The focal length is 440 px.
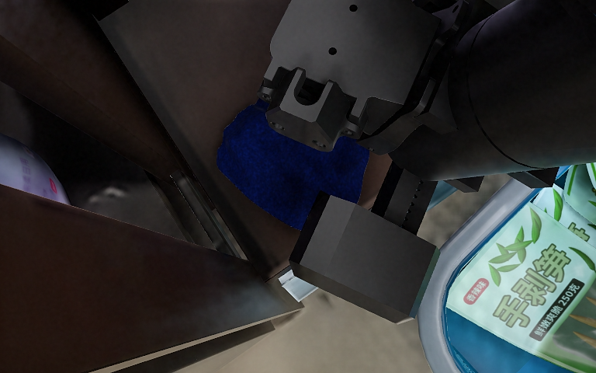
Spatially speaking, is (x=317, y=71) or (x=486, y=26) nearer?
(x=486, y=26)

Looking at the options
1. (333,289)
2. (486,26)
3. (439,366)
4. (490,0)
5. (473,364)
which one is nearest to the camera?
(486,26)

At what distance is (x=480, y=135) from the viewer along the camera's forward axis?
0.146 meters

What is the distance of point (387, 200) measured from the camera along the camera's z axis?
0.668ft

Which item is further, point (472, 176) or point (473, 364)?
point (473, 364)

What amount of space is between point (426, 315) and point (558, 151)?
148mm

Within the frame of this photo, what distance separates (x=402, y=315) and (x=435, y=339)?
6.7 centimetres

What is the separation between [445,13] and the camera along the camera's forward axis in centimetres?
17.2

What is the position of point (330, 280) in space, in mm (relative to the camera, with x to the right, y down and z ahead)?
(14, 40, 186)

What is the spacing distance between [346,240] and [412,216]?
0.139ft

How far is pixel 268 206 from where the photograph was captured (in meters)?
0.329

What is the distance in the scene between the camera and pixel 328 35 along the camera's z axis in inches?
6.75

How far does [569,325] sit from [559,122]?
357 mm

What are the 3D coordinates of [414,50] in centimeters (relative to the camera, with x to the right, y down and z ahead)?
(4.4, -5.2, 16.9)

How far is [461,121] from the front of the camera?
15.0cm

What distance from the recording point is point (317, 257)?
0.189 meters

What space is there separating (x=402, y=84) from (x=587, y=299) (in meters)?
0.347

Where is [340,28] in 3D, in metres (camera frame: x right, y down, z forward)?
(0.016, -0.061, 0.172)

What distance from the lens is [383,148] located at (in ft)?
0.620

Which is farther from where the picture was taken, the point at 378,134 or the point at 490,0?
the point at 490,0

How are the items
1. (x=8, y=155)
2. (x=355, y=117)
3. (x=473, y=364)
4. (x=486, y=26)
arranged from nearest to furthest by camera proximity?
(x=486, y=26) < (x=355, y=117) < (x=8, y=155) < (x=473, y=364)

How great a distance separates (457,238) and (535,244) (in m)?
0.197

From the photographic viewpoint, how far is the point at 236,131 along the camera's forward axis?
338 millimetres
